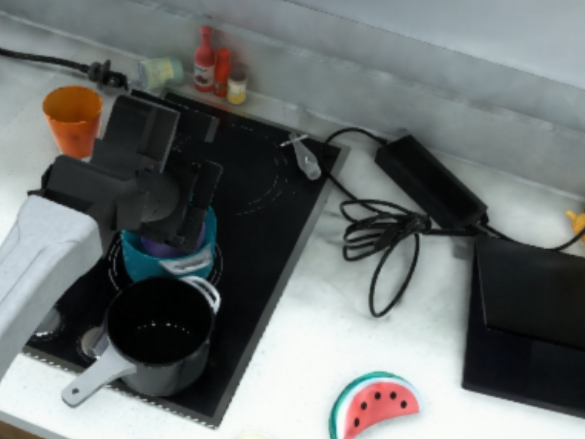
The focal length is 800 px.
**Report the depth value at the black power adapter at (452, 200). I need it in inches.**
43.1

**Measure the orange cup at (79, 109) to the red bottle at (208, 52), straight line. I need it in inches.**
8.2

**Camera-to-orange cup at (79, 109) range, in inches?**
44.0

**Let me know whether the black pot at (171, 344) is farther from the camera than 80 inches. Yes or no?**
no

**I want the depth gap: how far behind the point at (472, 392) is the red bottle at (208, 52), in inches?**
10.1

**Depth check: which is nearer the camera, the point at (396, 22) or the point at (501, 186)?**
point at (396, 22)

**At what distance from the camera does the point at (33, 172) appear, in inches?**
42.8

**Looking at this photo, would you say the point at (573, 161) is nearer to the camera than the point at (561, 418)? Yes or no?**
no

